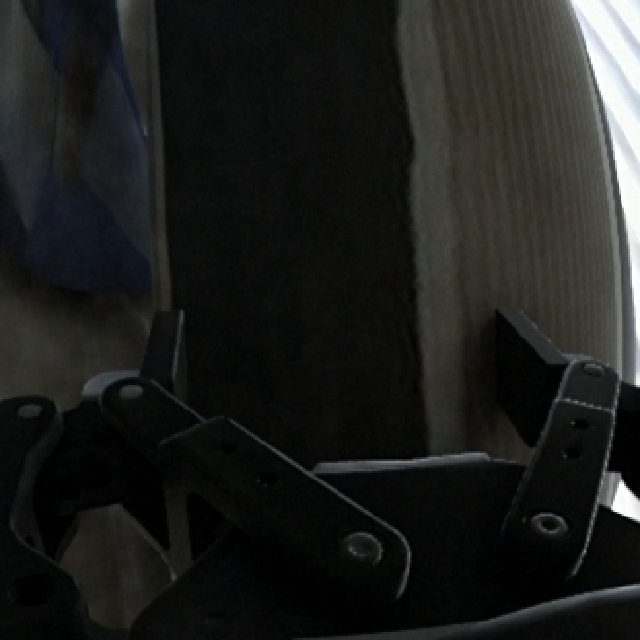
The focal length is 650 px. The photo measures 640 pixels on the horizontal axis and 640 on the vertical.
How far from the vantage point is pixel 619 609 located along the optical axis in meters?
0.04

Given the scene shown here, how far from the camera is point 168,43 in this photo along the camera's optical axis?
186 millimetres

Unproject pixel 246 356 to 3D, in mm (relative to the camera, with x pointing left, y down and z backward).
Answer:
(20, 10, -176)

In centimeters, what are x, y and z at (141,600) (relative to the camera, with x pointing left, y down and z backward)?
(6.3, 10.3, -21.6)

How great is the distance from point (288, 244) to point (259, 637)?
111 millimetres

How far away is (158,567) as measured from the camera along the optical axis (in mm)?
231

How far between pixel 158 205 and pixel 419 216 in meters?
0.09

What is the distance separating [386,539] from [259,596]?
0.68 inches

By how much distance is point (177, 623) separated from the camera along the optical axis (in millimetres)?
71

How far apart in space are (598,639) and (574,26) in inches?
8.51

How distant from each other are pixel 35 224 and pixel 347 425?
0.385 feet

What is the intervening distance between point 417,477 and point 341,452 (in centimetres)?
6.0

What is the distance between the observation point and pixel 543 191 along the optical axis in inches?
6.74

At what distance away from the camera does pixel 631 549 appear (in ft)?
0.27

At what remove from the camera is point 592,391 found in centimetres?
11.9

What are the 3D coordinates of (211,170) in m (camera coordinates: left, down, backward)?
(0.031, -0.043, -0.181)

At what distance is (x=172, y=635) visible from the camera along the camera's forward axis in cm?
6.9

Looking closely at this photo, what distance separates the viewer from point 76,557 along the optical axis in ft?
0.64
